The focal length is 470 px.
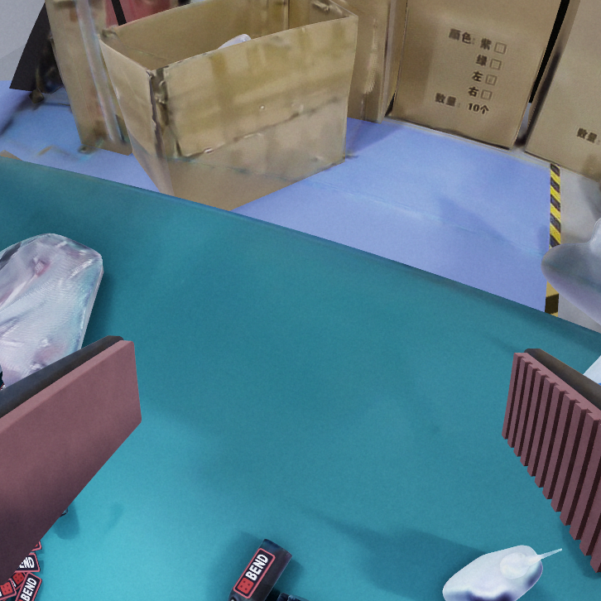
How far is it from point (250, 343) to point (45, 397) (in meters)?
0.333

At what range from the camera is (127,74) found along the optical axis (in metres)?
1.263

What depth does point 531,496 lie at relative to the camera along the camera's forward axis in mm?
304

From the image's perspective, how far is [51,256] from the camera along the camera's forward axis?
414mm

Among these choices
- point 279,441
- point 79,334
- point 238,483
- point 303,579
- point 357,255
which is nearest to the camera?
point 303,579

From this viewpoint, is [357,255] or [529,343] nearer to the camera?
[529,343]

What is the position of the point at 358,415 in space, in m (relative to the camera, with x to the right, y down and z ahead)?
(0.044, 0.089, 0.353)

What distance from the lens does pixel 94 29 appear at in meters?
1.436

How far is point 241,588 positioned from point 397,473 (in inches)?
5.54

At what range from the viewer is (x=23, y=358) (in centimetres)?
32.5

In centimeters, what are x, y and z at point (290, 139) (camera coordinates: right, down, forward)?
(-4.1, -56.5, 158.1)

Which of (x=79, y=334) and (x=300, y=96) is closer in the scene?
(x=79, y=334)

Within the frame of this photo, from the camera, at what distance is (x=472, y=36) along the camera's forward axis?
5.274 feet

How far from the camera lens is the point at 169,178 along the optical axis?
1393 millimetres

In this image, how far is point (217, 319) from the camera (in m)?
0.412

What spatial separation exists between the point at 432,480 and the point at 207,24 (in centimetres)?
187.9

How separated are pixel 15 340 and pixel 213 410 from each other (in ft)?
0.561
